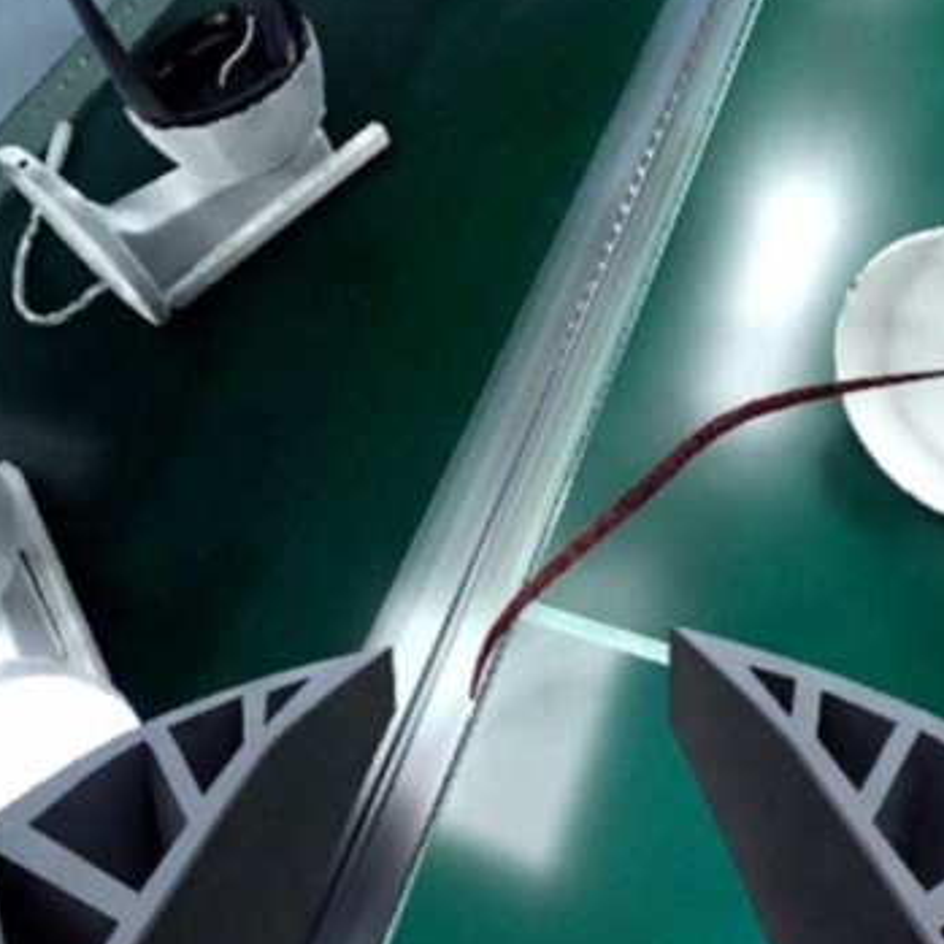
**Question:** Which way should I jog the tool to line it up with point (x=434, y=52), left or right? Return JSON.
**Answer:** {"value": "left"}

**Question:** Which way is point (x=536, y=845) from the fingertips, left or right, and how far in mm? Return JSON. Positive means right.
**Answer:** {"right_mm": 5}

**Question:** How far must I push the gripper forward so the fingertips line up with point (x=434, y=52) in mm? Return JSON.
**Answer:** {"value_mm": 390}

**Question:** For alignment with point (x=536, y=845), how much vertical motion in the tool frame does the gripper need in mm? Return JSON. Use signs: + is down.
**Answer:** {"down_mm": 107}

